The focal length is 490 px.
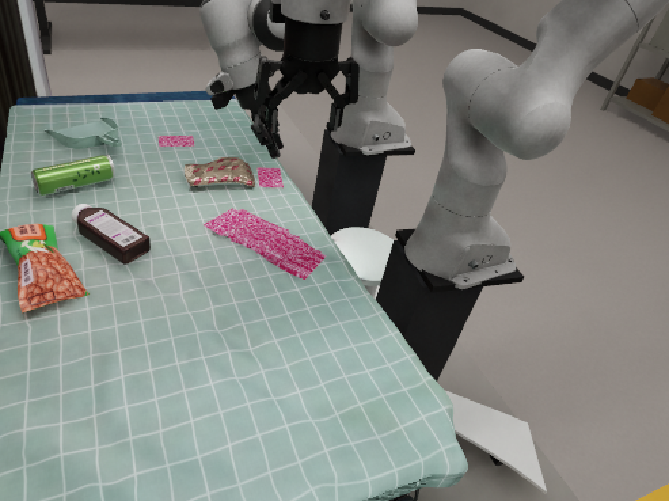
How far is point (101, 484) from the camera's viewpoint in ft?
1.861

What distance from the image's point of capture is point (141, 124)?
1242 mm

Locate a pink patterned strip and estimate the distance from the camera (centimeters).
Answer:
(296,253), 94.5 centimeters

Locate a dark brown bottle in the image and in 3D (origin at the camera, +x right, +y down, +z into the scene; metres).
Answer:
[128,250], at (-0.359, 0.000, 0.830)

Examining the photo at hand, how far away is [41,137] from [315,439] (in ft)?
3.159

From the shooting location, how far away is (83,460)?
0.584m

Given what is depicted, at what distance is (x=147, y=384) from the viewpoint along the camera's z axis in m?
0.681

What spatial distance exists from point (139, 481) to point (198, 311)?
278 mm

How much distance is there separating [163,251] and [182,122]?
1.740 feet

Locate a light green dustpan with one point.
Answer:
(88, 132)

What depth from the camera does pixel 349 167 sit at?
1328 mm

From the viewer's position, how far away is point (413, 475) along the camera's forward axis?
670 millimetres

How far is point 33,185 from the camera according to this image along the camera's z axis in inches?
38.41

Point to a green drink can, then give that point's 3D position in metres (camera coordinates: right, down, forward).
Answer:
(63,174), at (-0.545, -0.153, 0.944)

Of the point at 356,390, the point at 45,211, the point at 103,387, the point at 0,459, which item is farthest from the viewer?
the point at 45,211

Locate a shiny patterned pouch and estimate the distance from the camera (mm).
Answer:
(232,174), 1074 mm

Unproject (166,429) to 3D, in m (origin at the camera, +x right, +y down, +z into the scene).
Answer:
(-0.221, 0.234, 0.638)

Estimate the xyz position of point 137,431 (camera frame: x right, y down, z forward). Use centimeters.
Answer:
(-25.5, 23.3, 62.8)

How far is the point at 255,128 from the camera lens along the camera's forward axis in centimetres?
99.5

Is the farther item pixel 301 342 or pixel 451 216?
pixel 451 216

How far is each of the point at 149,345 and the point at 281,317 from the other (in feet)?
0.701

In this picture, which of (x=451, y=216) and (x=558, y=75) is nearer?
(x=558, y=75)
